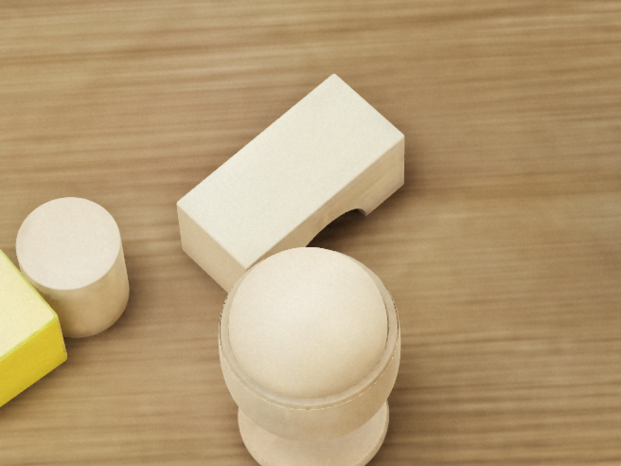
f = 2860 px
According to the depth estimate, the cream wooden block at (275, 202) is 0.799 m from the camera.
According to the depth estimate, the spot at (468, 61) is 0.853 m from the camera.
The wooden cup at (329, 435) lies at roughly 0.754 m from the camera.
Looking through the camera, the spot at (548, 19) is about 0.859 m away.
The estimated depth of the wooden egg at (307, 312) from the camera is 0.728 m.
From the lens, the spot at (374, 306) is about 0.738 m away.
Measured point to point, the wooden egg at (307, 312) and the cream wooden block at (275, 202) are 0.077 m apart.
